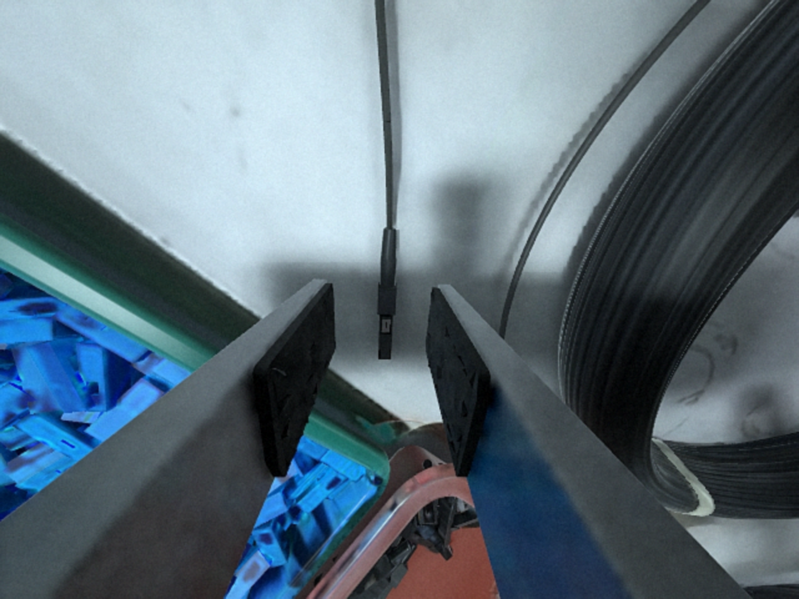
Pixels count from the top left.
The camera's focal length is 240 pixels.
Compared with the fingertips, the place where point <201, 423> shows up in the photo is lower.
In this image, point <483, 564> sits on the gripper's right.
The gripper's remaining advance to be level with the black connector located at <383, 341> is 1 inch.
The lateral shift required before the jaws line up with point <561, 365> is 3 inches to the right.
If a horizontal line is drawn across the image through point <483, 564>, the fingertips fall above it.
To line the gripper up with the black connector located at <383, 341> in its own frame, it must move 1 inch down.
